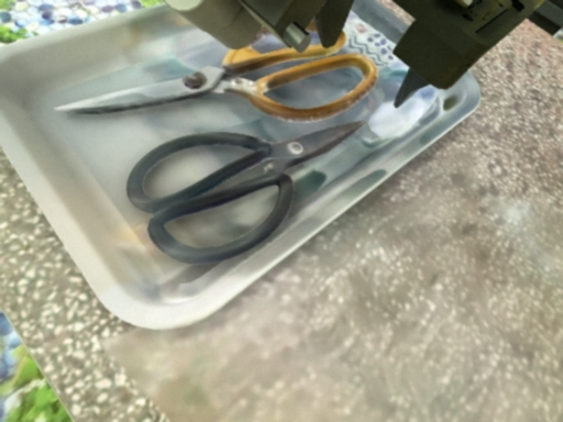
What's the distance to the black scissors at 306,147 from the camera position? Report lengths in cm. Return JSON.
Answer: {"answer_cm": 20.1}
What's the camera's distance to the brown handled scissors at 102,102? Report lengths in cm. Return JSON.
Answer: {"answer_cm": 18.7}
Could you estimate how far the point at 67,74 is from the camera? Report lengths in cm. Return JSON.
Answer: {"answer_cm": 19.9}
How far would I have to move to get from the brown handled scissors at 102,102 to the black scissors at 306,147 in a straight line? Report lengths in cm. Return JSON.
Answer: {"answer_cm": 12.8}
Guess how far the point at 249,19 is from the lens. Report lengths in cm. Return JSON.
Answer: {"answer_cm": 7.4}
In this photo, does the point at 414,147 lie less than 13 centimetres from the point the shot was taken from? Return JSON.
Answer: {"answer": false}
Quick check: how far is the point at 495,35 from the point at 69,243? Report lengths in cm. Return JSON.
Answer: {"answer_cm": 17.2}
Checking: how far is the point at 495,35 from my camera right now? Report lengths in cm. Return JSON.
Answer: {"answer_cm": 8.5}
